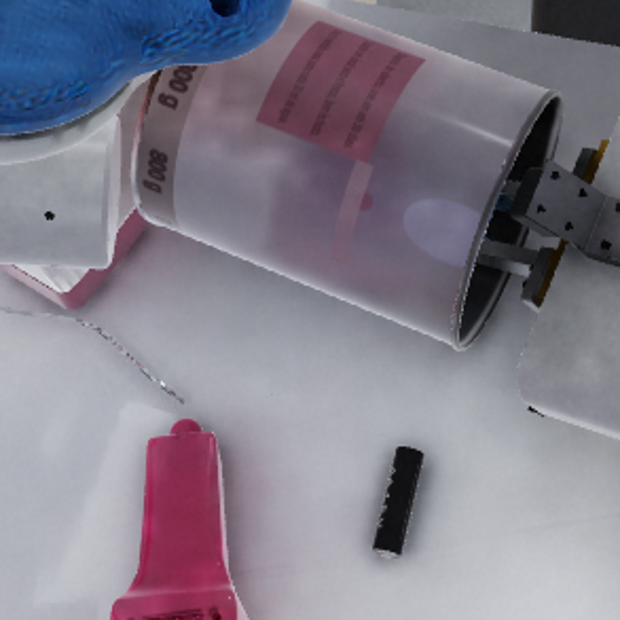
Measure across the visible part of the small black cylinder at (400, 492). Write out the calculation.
Actual size ~ 5.0 cm
Edge pixels: (386, 556), (410, 448)
Size in the image = sqrt((410 - 386)**2 + (556 - 448)**2) = 111 px
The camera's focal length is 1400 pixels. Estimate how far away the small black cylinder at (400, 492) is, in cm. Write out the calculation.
Distance from the camera = focal length * actual size / size in the image = 1400 * 5.0 / 111 = 63.1 cm
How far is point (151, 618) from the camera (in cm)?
59.4
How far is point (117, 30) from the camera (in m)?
0.21
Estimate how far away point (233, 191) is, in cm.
62.3
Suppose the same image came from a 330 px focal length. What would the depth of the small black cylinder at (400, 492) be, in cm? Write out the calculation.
Distance from the camera = focal length * actual size / size in the image = 330 * 5.0 / 111 = 14.9 cm
